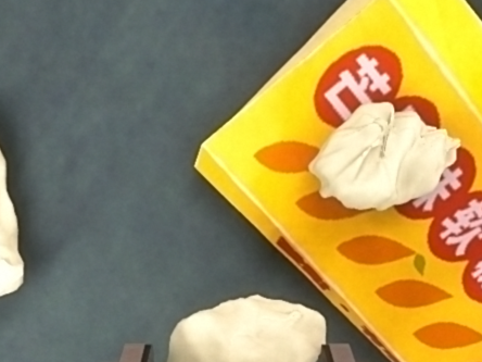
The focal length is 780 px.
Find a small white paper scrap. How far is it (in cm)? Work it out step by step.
Location: (392, 147)
Endpoints: (350, 207), (416, 113)
Size in pixels = sqrt((416 - 350)**2 + (207 - 113)**2) = 115 px
Physical size ~ 3.1 cm
Depth = focal length * physical size / size in pixels = 780 * 3.1 / 115 = 21.0 cm
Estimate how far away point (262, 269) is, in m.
0.264
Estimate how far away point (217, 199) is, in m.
0.255
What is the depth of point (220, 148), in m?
0.230
